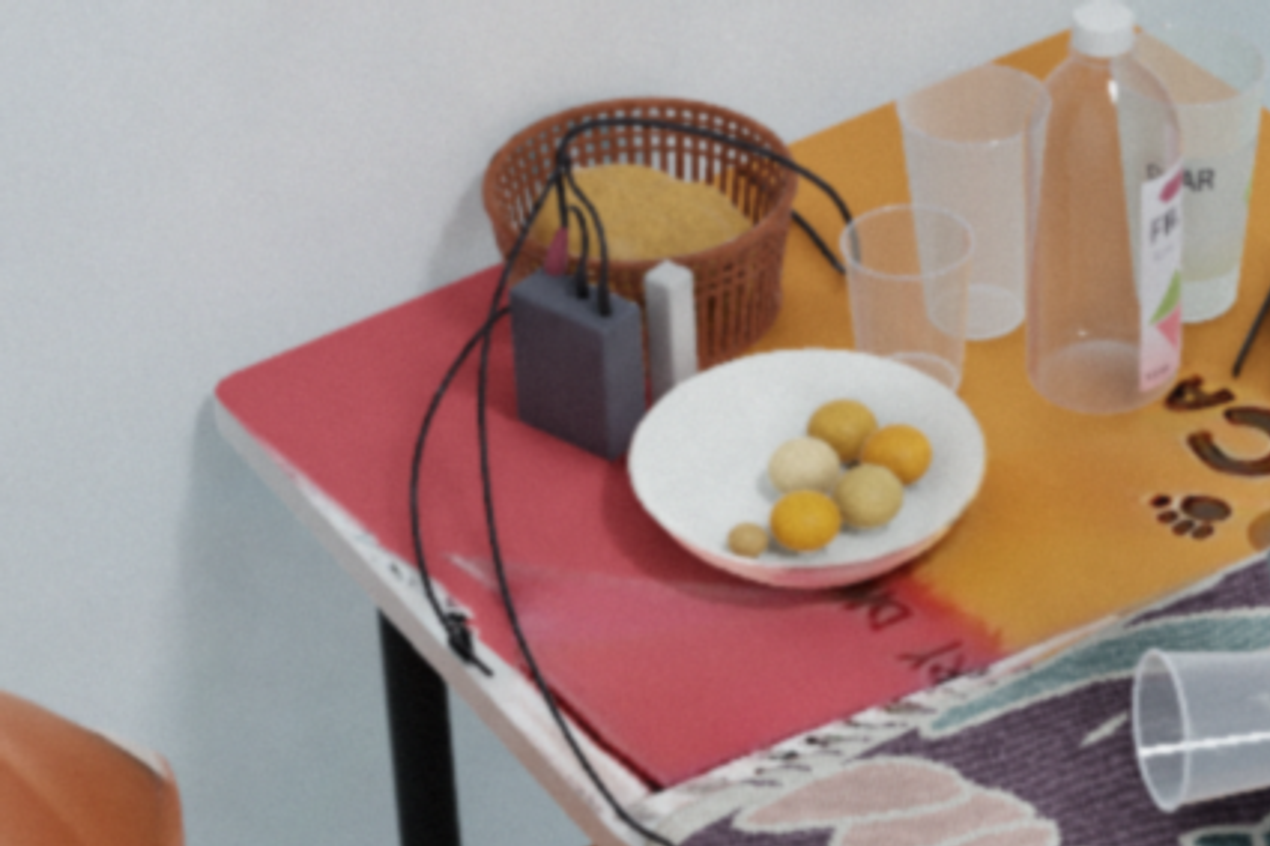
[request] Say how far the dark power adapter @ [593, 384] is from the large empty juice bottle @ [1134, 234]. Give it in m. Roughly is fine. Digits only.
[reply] 0.3
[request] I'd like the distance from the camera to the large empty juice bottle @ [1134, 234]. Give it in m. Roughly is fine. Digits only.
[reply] 2.9
